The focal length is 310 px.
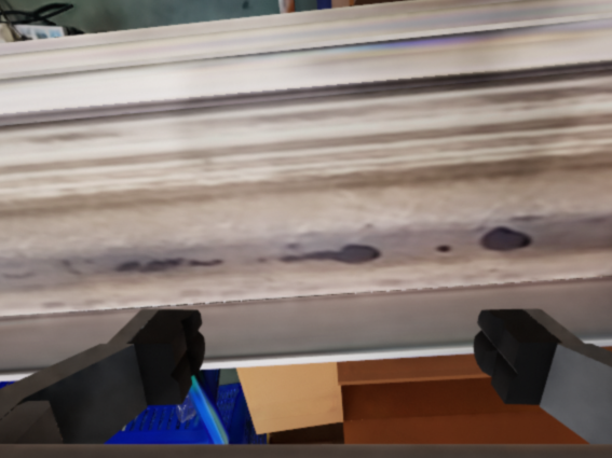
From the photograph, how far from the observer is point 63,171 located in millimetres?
195

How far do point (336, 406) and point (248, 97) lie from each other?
15.49 inches

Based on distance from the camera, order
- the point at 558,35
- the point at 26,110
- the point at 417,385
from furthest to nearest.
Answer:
the point at 417,385
the point at 26,110
the point at 558,35

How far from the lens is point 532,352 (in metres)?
0.068

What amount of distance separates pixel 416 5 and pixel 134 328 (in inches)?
5.57

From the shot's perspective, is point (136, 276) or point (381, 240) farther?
point (136, 276)

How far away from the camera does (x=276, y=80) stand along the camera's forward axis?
16.9cm

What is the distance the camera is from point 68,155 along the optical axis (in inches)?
7.48

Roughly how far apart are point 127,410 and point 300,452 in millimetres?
54

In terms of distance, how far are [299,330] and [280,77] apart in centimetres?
14.9

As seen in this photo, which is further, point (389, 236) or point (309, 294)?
point (309, 294)

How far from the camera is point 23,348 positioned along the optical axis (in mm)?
218

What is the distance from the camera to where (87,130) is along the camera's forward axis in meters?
0.183

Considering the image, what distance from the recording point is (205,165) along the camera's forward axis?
18.9cm

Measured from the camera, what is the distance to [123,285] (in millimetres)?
232

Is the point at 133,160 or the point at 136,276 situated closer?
the point at 133,160

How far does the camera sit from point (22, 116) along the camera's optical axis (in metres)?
0.188

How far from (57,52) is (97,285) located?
164 millimetres

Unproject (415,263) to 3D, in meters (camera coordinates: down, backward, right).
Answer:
(0.024, -0.214, 0.076)

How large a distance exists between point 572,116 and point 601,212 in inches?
2.76

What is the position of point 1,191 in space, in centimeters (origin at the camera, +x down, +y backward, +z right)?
(-2.3, -20.2, -18.6)

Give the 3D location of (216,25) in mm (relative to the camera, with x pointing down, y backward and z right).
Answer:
(-78, -125, -34)

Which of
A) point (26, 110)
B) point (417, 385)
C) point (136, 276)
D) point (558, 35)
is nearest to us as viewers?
point (558, 35)
